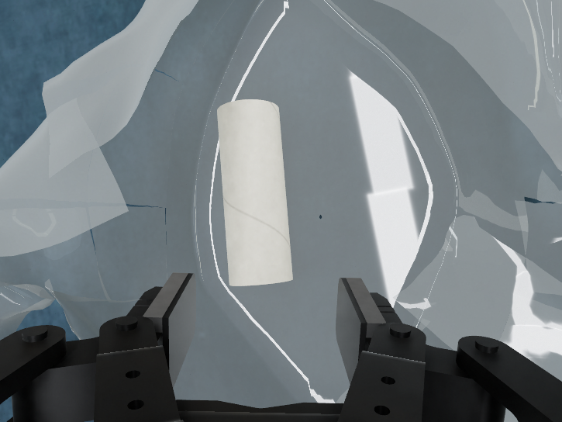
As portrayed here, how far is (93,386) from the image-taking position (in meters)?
0.104

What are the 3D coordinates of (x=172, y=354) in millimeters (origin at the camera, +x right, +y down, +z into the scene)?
(-29, 38, 123)

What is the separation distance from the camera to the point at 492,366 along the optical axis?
0.097m

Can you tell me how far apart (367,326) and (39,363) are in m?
0.075

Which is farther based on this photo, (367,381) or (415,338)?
(415,338)

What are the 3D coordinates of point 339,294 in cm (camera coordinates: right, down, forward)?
(1.9, 2.7, 15.3)

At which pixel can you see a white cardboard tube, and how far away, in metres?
(241, 122), 0.273 metres

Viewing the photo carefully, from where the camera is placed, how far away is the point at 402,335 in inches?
4.25

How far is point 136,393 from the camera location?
2.97 inches

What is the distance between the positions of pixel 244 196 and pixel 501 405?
0.618 ft

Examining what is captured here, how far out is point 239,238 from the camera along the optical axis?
0.270 metres

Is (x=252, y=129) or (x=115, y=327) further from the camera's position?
(x=252, y=129)

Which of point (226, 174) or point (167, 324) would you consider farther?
point (226, 174)

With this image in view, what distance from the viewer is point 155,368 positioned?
0.273ft

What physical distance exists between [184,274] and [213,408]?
2.72 inches

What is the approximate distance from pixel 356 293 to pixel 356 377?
56mm

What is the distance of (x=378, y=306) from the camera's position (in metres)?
0.139

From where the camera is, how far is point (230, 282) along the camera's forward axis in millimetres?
278
